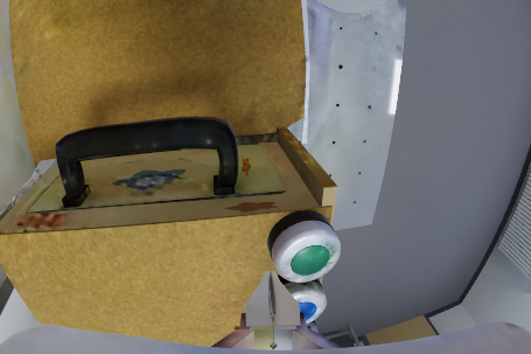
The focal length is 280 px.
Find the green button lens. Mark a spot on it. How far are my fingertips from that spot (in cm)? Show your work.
Where the fingertips would meet: pixel (270, 282), depth ≈ 17.9 cm
Green button lens: pixel (313, 254), depth ≈ 25.8 cm
Forward = object depth - fingertip depth = 25.8 - 17.9 = 7.9 cm
Right of the fingertips ≈ 4.2 cm
Down from the fingertips ≈ -0.2 cm
Distance = √(forward² + right² + down²) = √(7.9² + 4.2² + (-0.2)²) = 8.9 cm
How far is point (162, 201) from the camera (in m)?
0.298
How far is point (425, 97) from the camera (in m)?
1.572
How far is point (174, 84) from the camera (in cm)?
39.5
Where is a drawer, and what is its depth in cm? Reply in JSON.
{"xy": [209, 165], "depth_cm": 38.0}
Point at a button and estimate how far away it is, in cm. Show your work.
Location: (287, 244)
Edge pixels: (273, 261), (334, 230)
Size in the image = √((334 - 273)² + (261 - 230)²) = 68 px
Physical size ≈ 6.6 cm
Distance = focal length × physical size / size in the image = 280 × 6.6 / 68 = 27.2 cm
